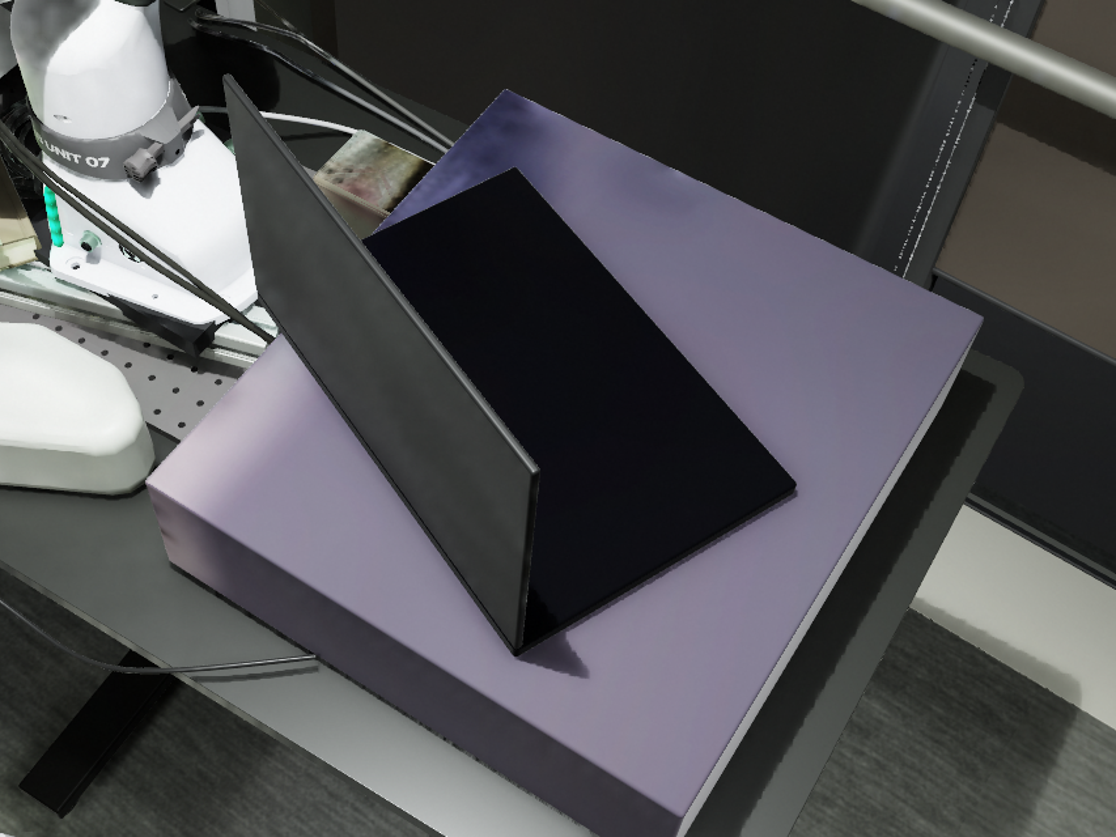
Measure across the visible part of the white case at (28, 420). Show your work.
Real size ≈ 13.0 cm
Endpoints: (22, 486), (38, 324)
Apparent size = √((38 - 22)² + (486 - 324)²) = 163 px
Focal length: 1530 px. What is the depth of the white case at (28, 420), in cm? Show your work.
Distance = focal length · real size / apparent size = 1530 · 13.0 / 163 = 122.0 cm
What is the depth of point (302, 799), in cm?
211.9
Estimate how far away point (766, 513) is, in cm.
107.7
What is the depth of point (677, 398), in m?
1.11
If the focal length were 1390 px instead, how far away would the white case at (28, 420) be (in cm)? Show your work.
Distance = focal length · real size / apparent size = 1390 · 13.0 / 163 = 110.9 cm
